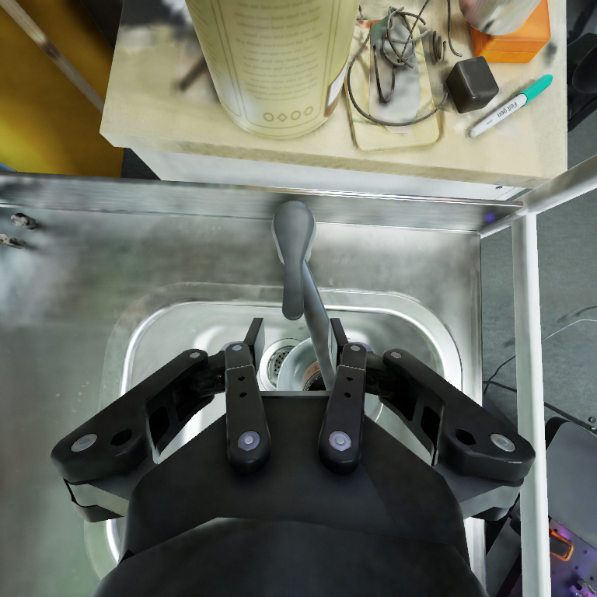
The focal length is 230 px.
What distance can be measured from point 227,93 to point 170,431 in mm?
353

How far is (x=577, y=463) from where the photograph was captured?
1.206 ft

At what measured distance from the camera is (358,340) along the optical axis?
449mm

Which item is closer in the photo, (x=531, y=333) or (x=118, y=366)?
(x=531, y=333)

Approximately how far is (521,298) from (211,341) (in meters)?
0.463

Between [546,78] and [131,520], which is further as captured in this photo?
[546,78]

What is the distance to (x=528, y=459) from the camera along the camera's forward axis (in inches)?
2.49

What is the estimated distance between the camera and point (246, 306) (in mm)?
310

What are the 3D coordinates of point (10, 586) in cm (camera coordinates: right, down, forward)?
(-34.0, 34.0, 27.4)

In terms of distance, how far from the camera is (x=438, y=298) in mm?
310

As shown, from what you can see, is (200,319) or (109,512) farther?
(200,319)

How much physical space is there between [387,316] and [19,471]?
0.506 metres

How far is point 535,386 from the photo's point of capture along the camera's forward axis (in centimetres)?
23.9

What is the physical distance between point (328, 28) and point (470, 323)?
35.8 centimetres

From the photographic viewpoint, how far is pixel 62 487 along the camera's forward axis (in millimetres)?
284

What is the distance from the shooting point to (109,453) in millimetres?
64

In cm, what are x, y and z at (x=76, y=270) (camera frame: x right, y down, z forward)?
(-29.6, -3.7, 30.9)
